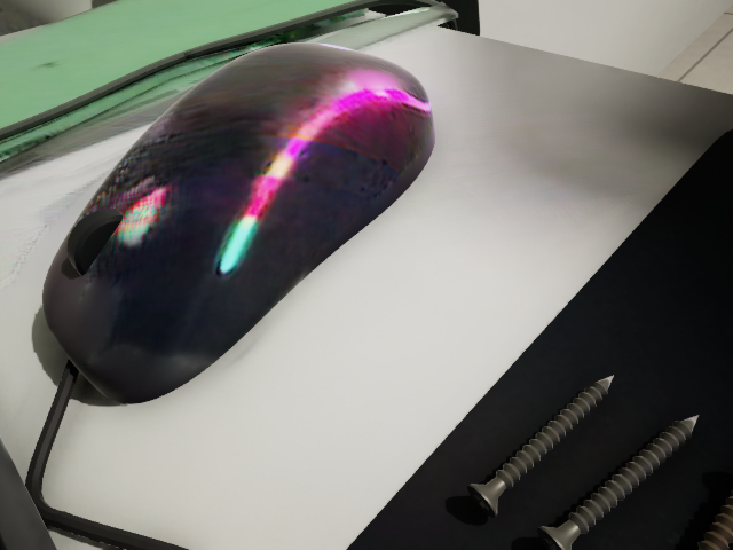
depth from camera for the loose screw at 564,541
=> About 0.090 m.
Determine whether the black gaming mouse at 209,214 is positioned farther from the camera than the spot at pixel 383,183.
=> no
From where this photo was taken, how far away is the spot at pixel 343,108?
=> Approximately 0.148 m.
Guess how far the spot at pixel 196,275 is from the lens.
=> About 0.132 m from the camera.
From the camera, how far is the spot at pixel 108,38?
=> The spot at pixel 108,38 sits about 0.313 m away.
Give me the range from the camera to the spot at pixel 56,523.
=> The depth is 0.118 m.
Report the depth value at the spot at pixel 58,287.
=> About 0.144 m from the camera.
